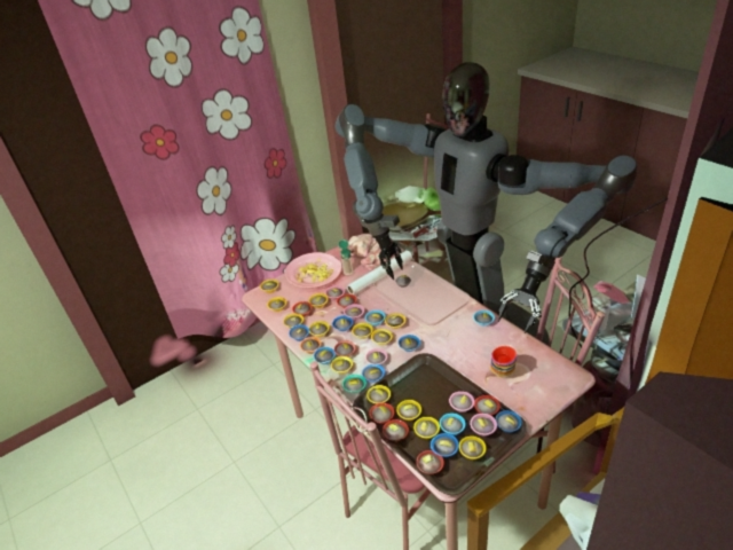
Relative to the camera, the spot at pixel <54, 423> is deeper than the clear tray near <426, 291> by sixty-one centimetres.
Relative to the camera, the spot at pixel <4, 268> is deeper than the yellow container near <478, 448> by seventy-eight centimetres.
Relative to the camera, the spot at pixel <486, 287> is deeper than the blue container near <442, 446> by seventy-seven centimetres.
Relative to the camera, the spot at pixel <97, 352> is deeper than the spot at pixel <538, 243> by ninety-five centimetres.
Relative to the camera, the spot at pixel <465, 203> is deeper than the spot at pixel <499, 453> by fifty centimetres.
The segment joining the clear tray near <426, 291> and the yellow container near <478, 448> has a length of seventy-seven centimetres.
